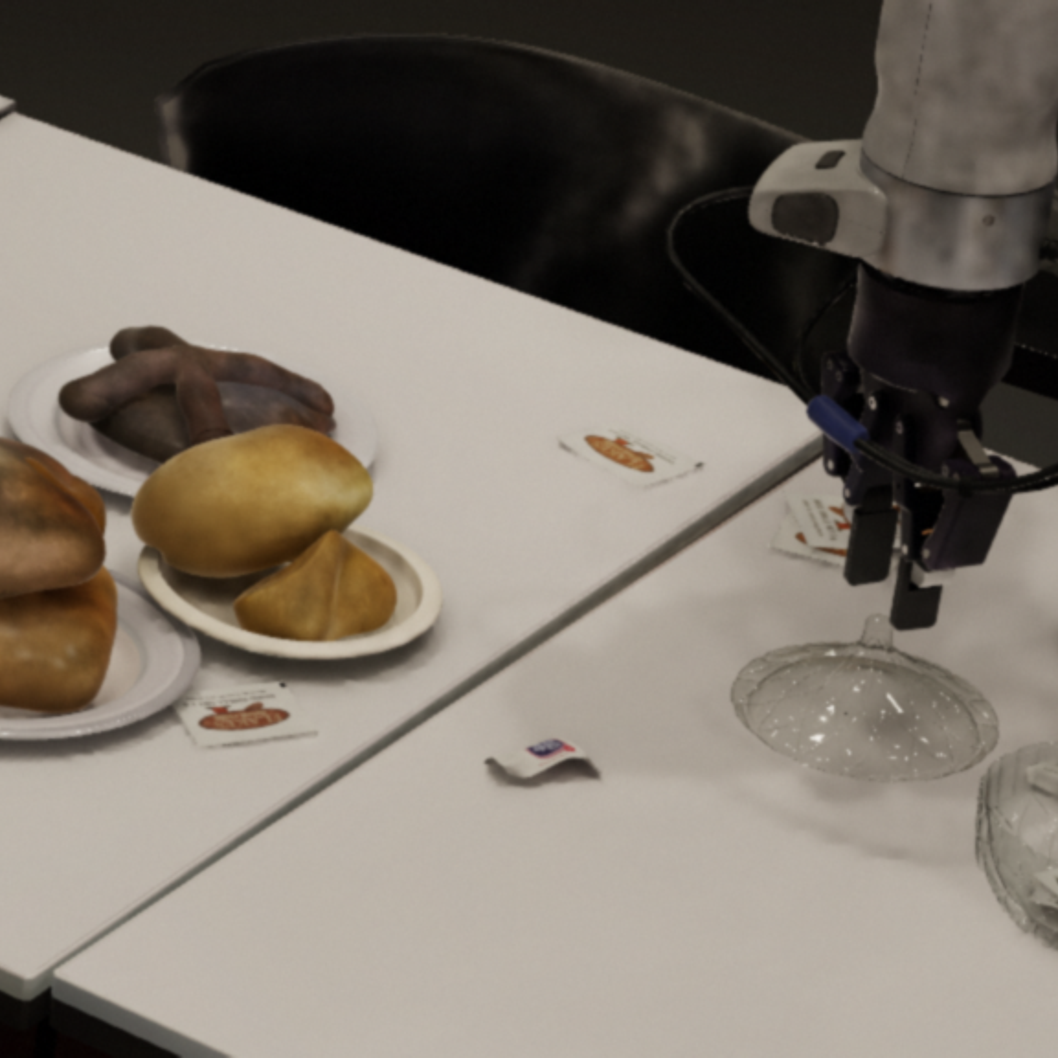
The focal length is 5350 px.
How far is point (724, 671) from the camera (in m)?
2.557
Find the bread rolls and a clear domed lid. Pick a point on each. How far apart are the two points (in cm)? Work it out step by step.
Bread rolls: at (230, 517), depth: about 252.7 cm
Clear domed lid: at (888, 697), depth: about 249.1 cm
Difference across the image: about 31.8 cm
Depth difference = 252.7 - 249.1 = 3.6 cm
Total distance = sqrt(difference across the image^2 + depth difference^2) = sqrt(31.8^2 + 3.6^2) = 32.0 cm
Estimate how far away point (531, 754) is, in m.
2.447
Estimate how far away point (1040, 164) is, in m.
2.365
